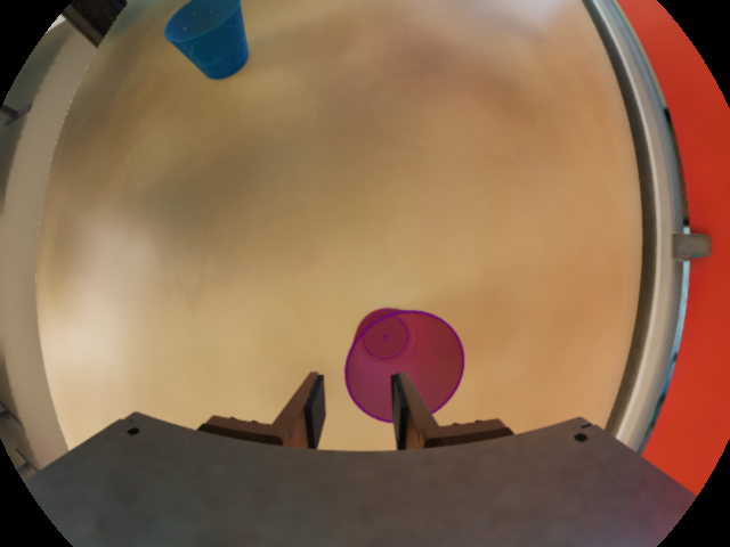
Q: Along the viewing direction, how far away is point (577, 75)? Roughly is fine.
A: 25 cm.
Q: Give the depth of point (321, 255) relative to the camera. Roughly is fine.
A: 23 cm.
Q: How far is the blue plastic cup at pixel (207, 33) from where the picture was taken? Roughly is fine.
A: 14 cm.
